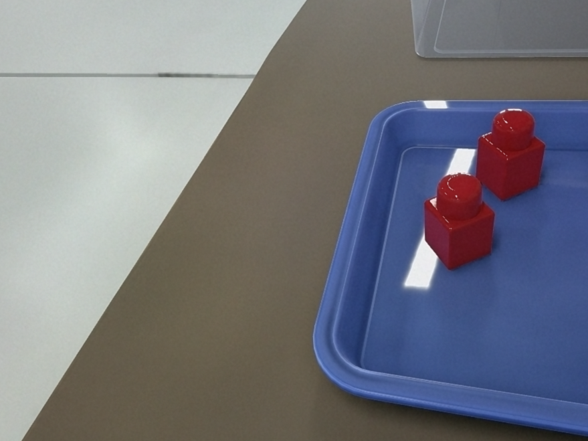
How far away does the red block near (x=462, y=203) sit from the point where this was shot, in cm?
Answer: 33.6 centimeters
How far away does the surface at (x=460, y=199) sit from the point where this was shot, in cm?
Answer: 33.5 centimeters
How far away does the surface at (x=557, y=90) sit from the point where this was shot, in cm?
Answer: 49.5 centimeters
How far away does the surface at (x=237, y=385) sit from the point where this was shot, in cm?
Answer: 33.8 centimeters
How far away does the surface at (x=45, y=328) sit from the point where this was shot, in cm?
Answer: 39.9 centimeters
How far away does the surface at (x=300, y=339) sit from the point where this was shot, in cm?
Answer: 35.4 centimeters
